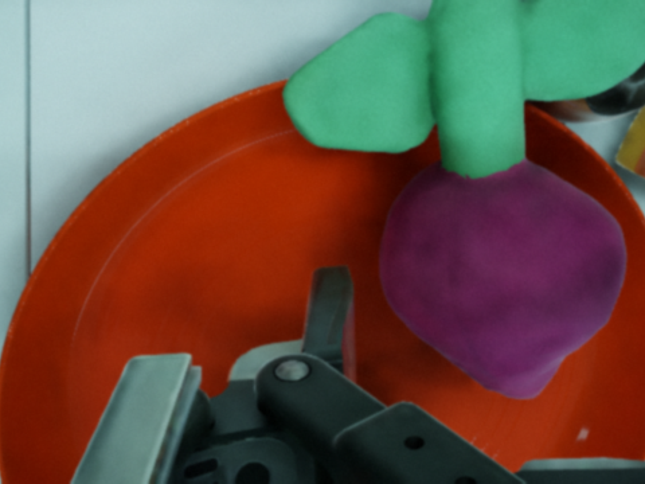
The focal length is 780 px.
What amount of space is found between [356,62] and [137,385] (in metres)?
0.088

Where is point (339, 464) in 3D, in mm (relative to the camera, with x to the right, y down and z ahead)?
(2, 28, 98)

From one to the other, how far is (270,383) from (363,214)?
97 millimetres

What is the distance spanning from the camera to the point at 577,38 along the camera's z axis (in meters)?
0.165

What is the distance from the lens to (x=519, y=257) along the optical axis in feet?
0.551

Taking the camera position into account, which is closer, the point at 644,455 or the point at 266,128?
the point at 266,128

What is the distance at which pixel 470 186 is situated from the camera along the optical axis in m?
0.170

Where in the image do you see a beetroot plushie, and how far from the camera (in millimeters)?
(456, 239), 170 millimeters

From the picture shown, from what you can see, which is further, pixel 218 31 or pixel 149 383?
pixel 218 31

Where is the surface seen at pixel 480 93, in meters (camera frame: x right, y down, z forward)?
(0.033, -0.031, 0.163)

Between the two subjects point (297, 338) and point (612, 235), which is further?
point (297, 338)

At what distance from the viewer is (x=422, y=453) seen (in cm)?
8.9

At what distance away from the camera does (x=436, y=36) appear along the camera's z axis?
164 mm

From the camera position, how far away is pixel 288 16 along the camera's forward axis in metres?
0.187

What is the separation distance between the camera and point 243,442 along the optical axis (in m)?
0.112

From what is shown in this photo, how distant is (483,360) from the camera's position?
0.187 metres

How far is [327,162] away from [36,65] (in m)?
0.072

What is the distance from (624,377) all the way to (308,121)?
0.131 metres
